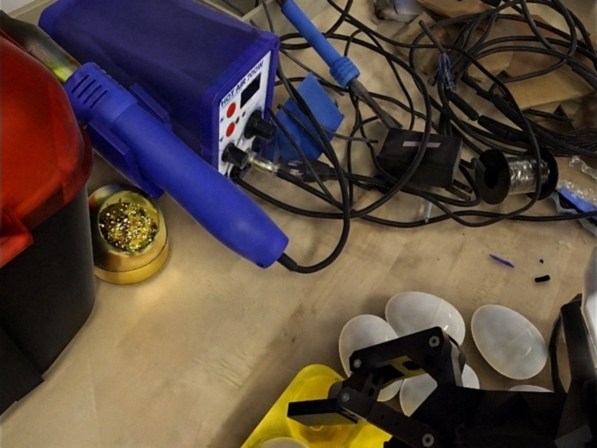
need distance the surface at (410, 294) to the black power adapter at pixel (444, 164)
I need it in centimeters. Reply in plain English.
It's about 13.9 centimeters.
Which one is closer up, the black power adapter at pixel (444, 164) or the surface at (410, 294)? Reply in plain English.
That would be the surface at (410, 294).
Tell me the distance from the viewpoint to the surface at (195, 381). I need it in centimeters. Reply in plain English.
Roughly 36.3 centimeters from the viewpoint.
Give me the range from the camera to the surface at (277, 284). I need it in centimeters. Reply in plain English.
Depth: 41.9 centimeters.
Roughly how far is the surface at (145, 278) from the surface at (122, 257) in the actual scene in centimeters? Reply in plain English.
Somewhere around 3.8 centimeters.
